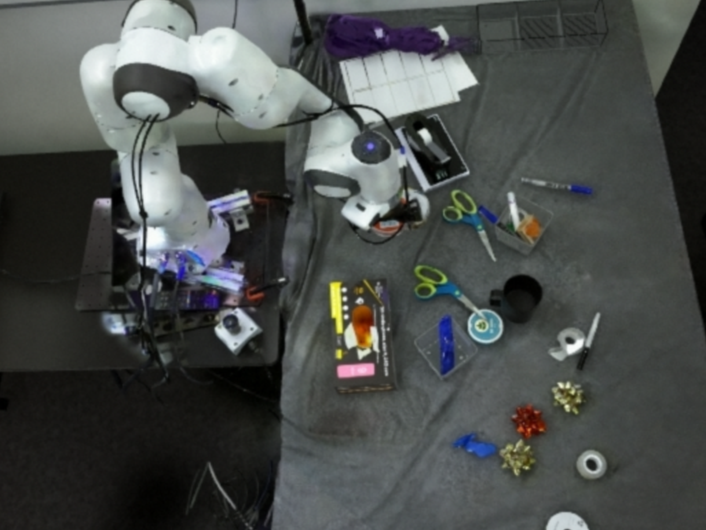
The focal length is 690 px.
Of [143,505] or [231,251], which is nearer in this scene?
[231,251]

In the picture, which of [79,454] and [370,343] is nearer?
[370,343]

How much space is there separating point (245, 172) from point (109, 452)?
110.4 cm

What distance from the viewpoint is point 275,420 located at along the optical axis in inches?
88.63

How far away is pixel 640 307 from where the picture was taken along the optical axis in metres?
1.53

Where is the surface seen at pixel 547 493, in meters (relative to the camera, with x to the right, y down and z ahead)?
(0.392, 0.461, 1.405)

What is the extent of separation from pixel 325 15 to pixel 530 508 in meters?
1.40

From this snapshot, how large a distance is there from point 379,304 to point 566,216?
0.50 m

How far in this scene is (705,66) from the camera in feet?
8.54

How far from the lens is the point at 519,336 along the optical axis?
153.8 cm

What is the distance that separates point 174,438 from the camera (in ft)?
7.43

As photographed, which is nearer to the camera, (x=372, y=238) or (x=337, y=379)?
(x=337, y=379)

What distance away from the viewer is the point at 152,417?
7.543ft

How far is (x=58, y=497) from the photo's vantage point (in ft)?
7.31

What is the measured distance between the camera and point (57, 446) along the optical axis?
2.30m

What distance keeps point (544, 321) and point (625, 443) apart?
0.30 metres

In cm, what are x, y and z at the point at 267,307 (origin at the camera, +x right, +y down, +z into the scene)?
(-20.0, 10.0, 163.0)

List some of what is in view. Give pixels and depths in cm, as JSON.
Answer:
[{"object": "white label sheets", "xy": [406, 84], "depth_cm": 183.4}, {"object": "black mug", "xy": [523, 303], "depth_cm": 153.4}, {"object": "stop switch box", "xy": [237, 322], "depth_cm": 151.2}, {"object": "white ribbon spool", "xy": [573, 521], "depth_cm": 136.0}]
